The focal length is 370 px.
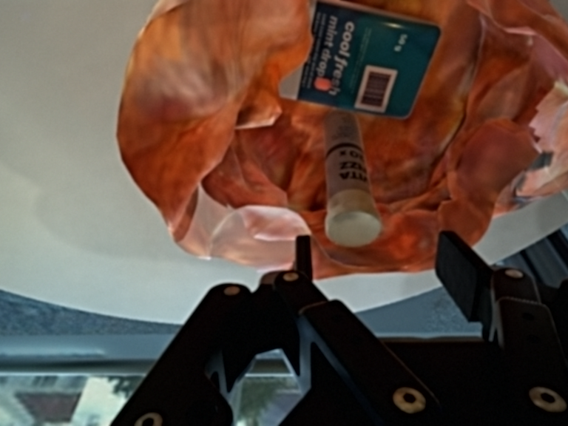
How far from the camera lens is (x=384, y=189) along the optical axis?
0.337 metres

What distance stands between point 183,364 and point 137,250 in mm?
362

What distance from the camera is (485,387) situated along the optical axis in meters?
0.079

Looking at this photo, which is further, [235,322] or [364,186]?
[364,186]

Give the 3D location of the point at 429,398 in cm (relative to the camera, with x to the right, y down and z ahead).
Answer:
(2.7, 3.4, 6.9)

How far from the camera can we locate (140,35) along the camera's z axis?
0.127 meters

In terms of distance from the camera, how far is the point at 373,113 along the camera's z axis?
248mm

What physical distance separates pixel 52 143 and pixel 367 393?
0.345 meters

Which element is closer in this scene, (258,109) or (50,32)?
(258,109)

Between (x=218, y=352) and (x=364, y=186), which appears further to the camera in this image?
(x=364, y=186)

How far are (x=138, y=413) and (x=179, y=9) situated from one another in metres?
0.118

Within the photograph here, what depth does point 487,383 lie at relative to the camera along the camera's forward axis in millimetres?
80

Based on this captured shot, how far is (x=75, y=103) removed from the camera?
11.69 inches

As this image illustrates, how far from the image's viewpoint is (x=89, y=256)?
16.97 inches

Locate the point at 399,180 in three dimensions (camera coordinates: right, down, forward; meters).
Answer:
(0.104, -0.029, 0.333)

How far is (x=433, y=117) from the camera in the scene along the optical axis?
0.952ft

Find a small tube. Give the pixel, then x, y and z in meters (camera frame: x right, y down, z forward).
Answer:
[345, 148], at (0.041, -0.043, 0.248)

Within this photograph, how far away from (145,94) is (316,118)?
0.173 meters
